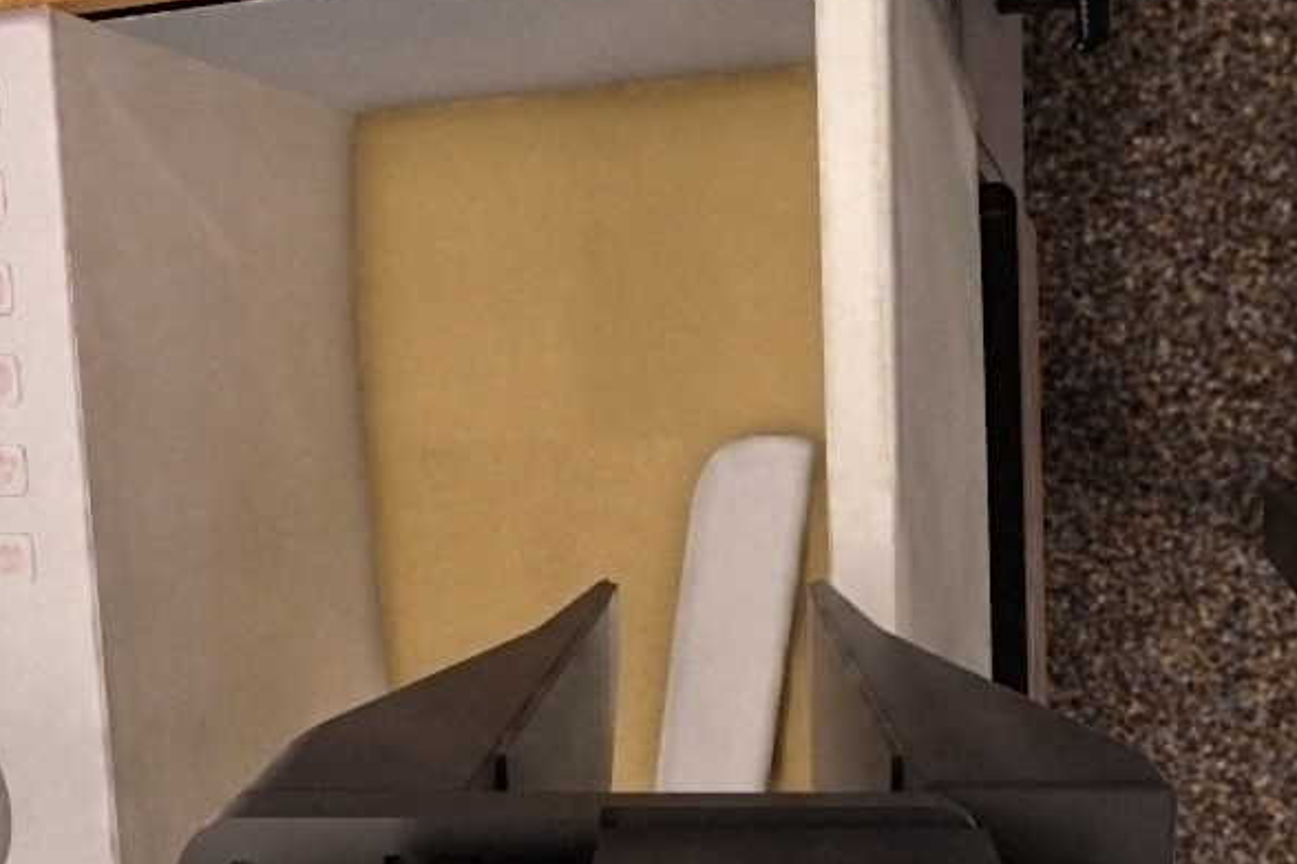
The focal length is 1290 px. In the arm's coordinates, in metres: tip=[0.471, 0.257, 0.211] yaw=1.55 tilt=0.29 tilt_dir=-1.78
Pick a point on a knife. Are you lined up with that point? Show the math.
Knife: pixel (699, 728)
Where the gripper would land: (884, 517)
Offset right in the picture ≈ -0.045 m
Offset up in the picture ≈ -0.053 m
Picture right, in the arm's axes = (cos(yaw), sin(yaw)) = (cos(1.55), sin(1.55)) = (0.021, 1.000)
Picture up, in the arm's axes = (-sin(yaw), cos(yaw)) = (-1.000, 0.021)
Move = offset right × picture right + offset up × picture up = -0.045 × (0.021, 1.000) + (-0.053) × (-1.000, 0.021) = (0.052, -0.046) m
Target = tip + move = (0.471, 0.257) + (0.052, -0.046) = (0.523, 0.211) m
Distance to move = √(0.052² + (-0.046)²) = 0.069 m
Lined up (within 0.02 m)? 0.069 ≥ 0.02, so no
